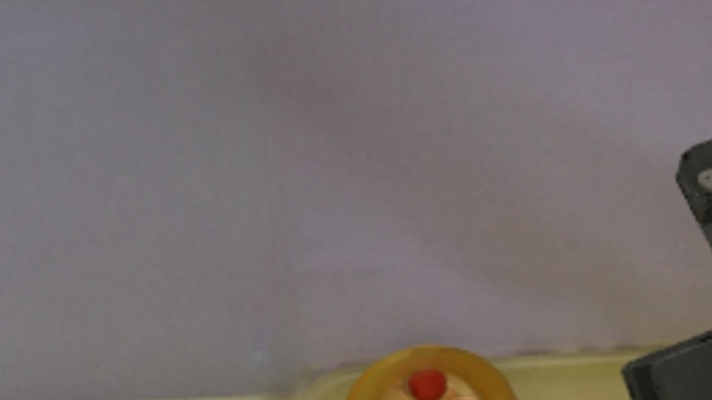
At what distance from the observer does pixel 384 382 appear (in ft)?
7.304

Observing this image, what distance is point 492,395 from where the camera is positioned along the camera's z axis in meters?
2.218

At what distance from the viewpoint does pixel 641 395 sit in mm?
2129

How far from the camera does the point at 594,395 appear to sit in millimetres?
2249

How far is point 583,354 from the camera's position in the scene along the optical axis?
2.249 meters

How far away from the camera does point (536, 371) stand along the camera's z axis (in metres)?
2.249

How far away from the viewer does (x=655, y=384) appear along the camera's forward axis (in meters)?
2.122

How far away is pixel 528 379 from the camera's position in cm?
225.0
